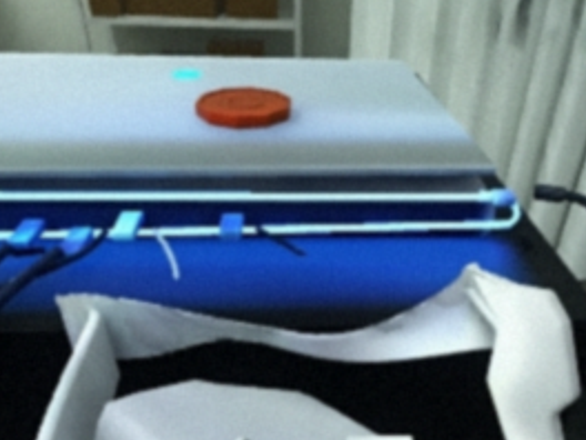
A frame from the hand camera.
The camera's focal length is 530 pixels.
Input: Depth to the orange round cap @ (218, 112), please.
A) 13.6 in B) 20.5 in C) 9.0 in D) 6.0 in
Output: A) 13.6 in
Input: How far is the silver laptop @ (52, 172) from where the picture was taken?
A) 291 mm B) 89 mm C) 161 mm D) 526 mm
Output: A) 291 mm
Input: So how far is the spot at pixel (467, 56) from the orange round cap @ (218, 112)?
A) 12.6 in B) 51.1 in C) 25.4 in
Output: B) 51.1 in
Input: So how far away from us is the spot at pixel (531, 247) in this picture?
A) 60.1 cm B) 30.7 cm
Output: B) 30.7 cm
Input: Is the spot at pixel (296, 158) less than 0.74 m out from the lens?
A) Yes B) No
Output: A) Yes
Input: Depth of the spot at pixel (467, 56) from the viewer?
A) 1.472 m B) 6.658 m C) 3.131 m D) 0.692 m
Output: A) 1.472 m
